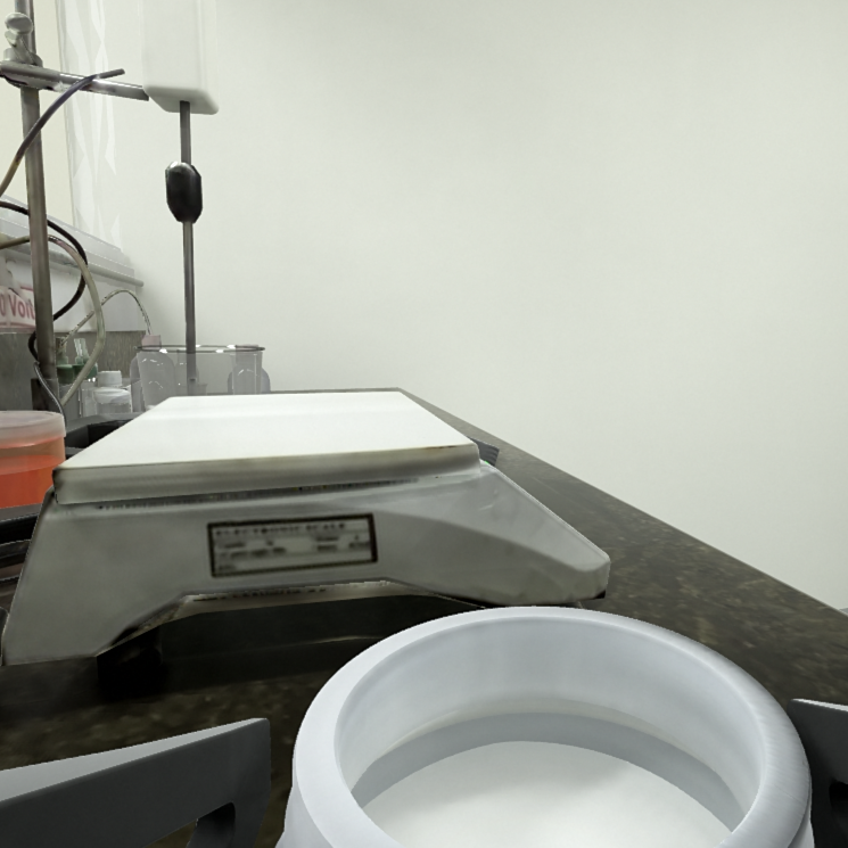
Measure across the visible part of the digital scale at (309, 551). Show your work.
True size ≈ 27.1 cm
Edges: (15, 587), (606, 553)
Size in pixels = √((606 - 15)² + (587 - 553)²) = 592 px
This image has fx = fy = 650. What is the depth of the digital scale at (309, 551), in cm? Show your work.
Depth = focal length × true size / size in pixels = 650 × 27.1 / 592 = 29.8 cm
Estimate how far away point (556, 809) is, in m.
0.129
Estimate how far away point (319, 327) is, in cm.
177.2
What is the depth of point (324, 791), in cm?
8.2
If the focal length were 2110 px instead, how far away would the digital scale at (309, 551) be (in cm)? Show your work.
Depth = focal length × true size / size in pixels = 2110 × 27.1 / 592 = 96.6 cm
